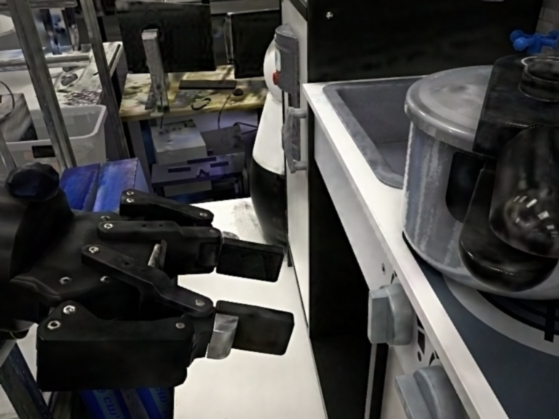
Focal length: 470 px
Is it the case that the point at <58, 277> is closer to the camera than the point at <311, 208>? Yes.
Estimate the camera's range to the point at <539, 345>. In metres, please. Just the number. 0.213
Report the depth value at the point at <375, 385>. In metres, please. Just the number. 0.412
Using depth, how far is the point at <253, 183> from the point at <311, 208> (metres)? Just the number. 0.460
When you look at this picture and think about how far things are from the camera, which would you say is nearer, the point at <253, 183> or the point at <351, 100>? point at <351, 100>
